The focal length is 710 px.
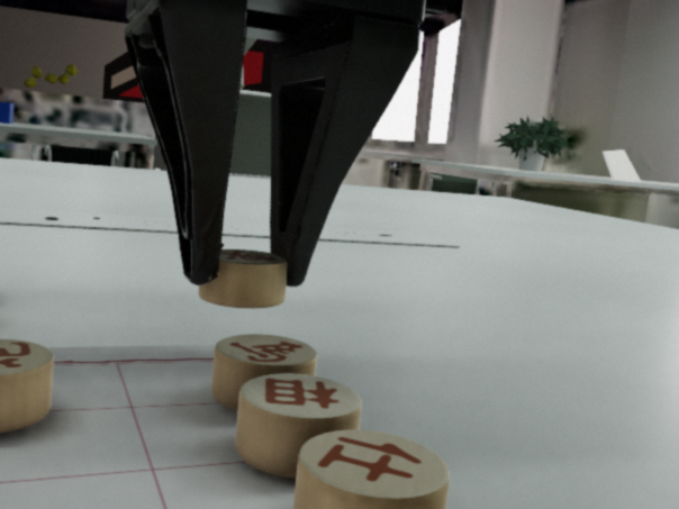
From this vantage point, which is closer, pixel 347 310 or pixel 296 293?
pixel 347 310

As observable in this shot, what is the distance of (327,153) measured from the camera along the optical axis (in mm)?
184

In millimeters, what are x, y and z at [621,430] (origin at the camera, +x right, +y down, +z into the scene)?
(72, 45, 187)

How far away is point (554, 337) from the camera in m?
0.279

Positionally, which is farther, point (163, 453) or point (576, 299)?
point (576, 299)

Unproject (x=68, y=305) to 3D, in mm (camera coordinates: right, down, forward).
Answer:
(-96, 18, 250)

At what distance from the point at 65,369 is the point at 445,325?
14.9 cm

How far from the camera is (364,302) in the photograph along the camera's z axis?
0.304 metres

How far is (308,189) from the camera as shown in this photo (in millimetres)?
188

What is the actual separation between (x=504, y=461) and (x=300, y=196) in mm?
84

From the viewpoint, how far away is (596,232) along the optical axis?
74.8 centimetres

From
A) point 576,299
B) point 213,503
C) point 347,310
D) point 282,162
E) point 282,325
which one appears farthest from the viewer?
point 576,299

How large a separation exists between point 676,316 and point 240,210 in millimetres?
367

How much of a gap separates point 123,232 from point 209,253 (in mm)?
260

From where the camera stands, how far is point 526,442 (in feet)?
0.568

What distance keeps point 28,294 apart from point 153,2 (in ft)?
0.466

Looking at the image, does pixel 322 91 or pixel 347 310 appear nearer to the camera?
pixel 322 91

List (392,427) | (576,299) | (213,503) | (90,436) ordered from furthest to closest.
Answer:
(576,299)
(392,427)
(90,436)
(213,503)

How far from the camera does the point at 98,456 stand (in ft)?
0.446

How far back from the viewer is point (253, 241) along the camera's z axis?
1.461 ft

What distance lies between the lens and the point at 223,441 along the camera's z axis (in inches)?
5.87

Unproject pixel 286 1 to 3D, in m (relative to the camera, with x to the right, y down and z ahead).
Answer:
(-0.013, -0.059, 0.165)

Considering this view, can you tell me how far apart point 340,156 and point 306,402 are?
0.072m
